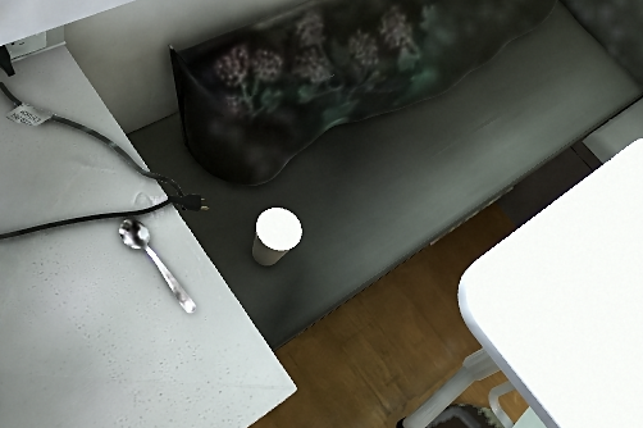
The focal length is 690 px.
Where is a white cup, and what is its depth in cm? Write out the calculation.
Pixel: (273, 223)
Endpoints: (257, 220), (288, 251)
Apparent size = √((288 − 257)² + (251 − 220)²) = 44 px
Physical size ≈ 8.7 cm
Depth = focal length × physical size / apparent size = 690 × 8.7 / 44 = 136.4 cm
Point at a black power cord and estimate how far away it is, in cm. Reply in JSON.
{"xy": [186, 201], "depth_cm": 99.1}
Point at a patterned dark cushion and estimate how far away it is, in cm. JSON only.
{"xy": [237, 90], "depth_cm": 132.5}
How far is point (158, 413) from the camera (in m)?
0.842
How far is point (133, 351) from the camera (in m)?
0.872
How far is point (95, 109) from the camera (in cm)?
103.6
